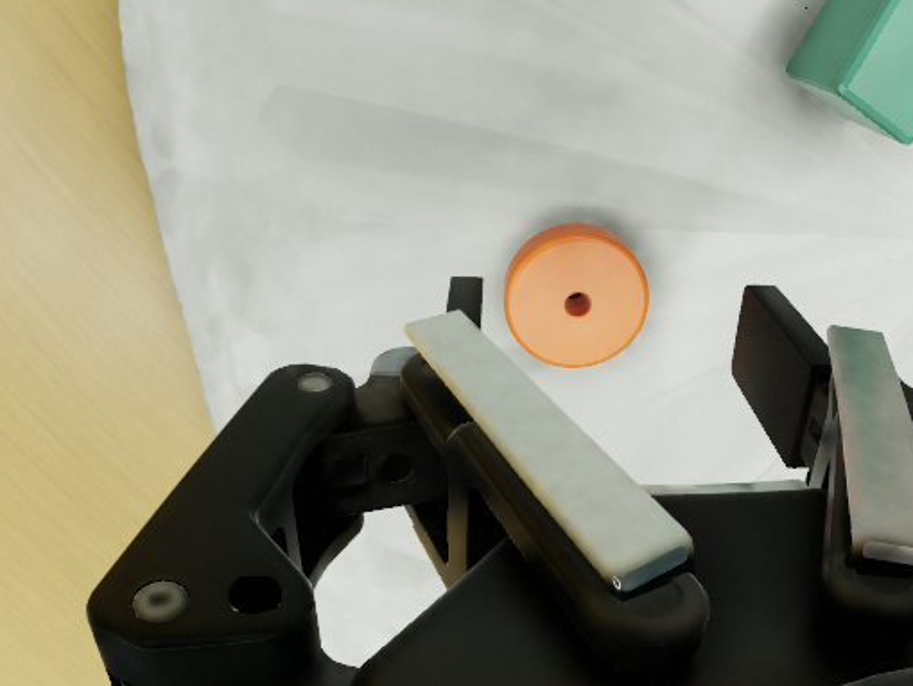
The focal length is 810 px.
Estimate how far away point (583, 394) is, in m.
0.218
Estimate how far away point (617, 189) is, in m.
0.198
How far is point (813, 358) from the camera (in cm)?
13.3
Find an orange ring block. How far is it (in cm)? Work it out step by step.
Pixel: (599, 252)
Edge pixels: (509, 328), (640, 263)
Apparent size = √((640 − 509)² + (328 − 263)²) = 146 px
True size ≈ 3.6 cm
Distance = focal length × true size / apparent size = 810 × 3.6 / 146 = 20.0 cm
